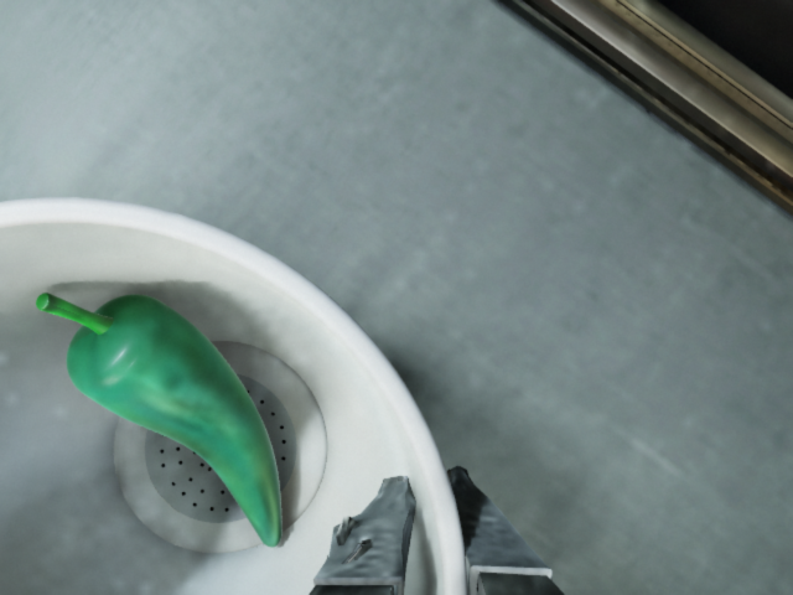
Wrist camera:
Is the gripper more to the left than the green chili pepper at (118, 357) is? No.
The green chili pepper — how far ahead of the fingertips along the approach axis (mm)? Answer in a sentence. Projected onto the approach axis, the distance from the fingertips to the green chili pepper comes to 31 millimetres.
